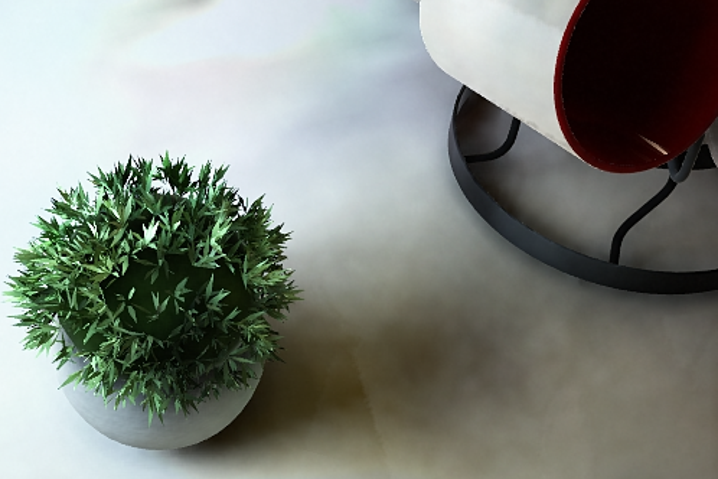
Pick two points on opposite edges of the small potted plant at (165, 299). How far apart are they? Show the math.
Physical span: about 10.4 cm
Edge pixels: (55, 199), (257, 382)
Span in the image = sqrt((257 - 55)^2 + (382 - 199)^2) = 273 px
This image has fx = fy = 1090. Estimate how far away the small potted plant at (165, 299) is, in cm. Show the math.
Distance from the camera = focal length * physical span / span in the image = 1090 * 10.4 / 273 = 41.5 cm
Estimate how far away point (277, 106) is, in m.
0.611
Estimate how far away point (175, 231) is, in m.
0.395
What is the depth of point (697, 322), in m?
0.521
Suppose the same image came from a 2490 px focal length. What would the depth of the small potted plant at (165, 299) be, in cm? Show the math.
Distance from the camera = focal length * physical span / span in the image = 2490 * 10.4 / 273 = 94.9 cm
